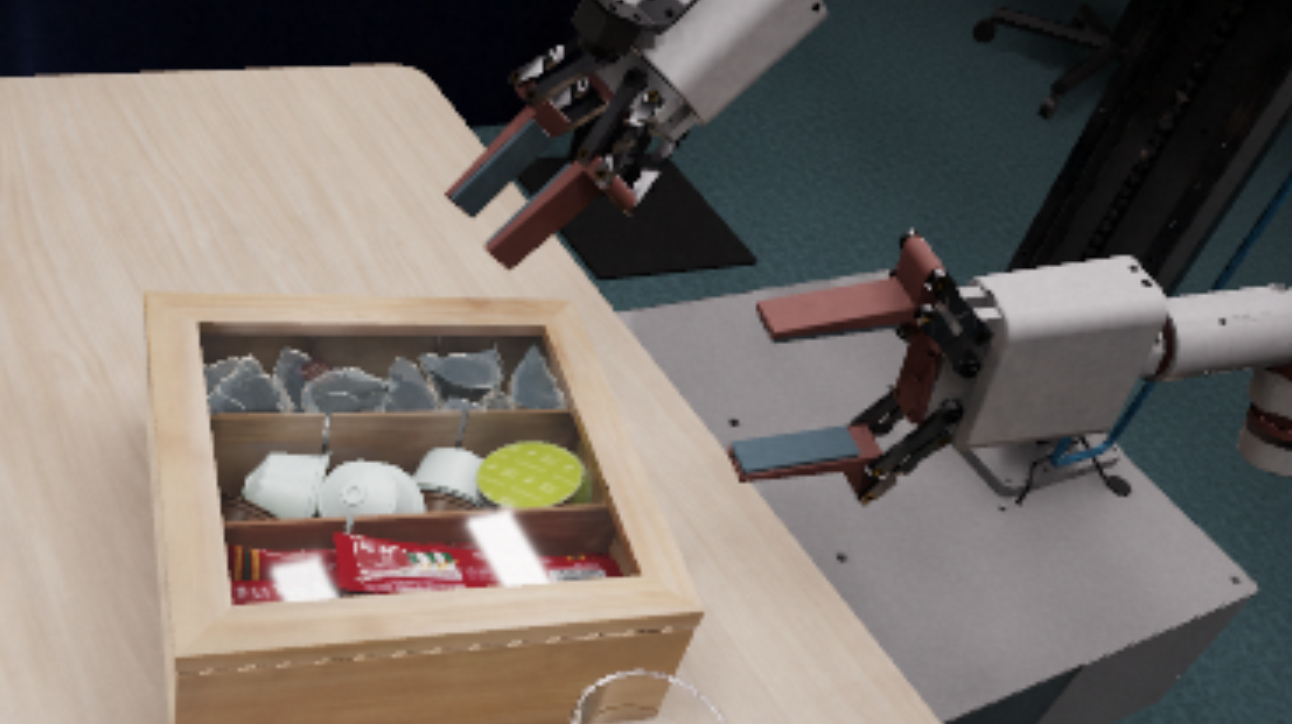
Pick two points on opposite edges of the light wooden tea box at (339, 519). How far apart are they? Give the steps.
Real size ≈ 23.1 cm
Edge pixels: (154, 534), (654, 495)
Size in the image = √((654 - 154)² + (534 - 495)²) = 502 px
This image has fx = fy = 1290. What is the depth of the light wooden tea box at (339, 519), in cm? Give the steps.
Depth = focal length · real size / size in the image = 1290 · 23.1 / 502 = 59.4 cm
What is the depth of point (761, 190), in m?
2.43
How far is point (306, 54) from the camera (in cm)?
198.5
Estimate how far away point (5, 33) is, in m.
1.69
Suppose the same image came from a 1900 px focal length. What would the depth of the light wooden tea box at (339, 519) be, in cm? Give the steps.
Depth = focal length · real size / size in the image = 1900 · 23.1 / 502 = 87.4 cm
